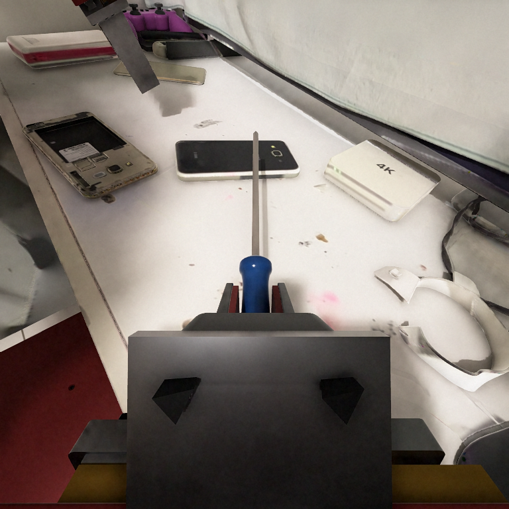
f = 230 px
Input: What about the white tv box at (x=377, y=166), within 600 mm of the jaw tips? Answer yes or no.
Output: Yes
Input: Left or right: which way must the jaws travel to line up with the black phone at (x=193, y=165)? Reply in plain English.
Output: To center on the black phone at (x=193, y=165), the arm must translate left.
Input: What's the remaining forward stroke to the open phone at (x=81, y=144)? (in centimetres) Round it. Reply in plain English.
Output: Along the tool axis, the open phone at (x=81, y=144) sits beyond the tool tip by 18 cm.
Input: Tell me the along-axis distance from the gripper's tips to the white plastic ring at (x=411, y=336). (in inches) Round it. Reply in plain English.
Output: The along-axis distance from the fingertips to the white plastic ring at (x=411, y=336) works out to 1 in.
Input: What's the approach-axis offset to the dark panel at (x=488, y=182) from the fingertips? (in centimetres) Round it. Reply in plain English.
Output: Along where the gripper points, the separation between its tips and the dark panel at (x=488, y=182) is 13 cm.
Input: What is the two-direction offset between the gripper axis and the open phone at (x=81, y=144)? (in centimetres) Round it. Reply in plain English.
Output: To line the gripper up with the open phone at (x=81, y=144) in its own frame, it should move 20 cm to the left and 9 cm up.
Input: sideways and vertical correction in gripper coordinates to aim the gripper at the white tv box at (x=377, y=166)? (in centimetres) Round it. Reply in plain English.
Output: The alignment correction needed for the white tv box at (x=377, y=166) in the gripper frame is 15 cm to the right and 6 cm up.
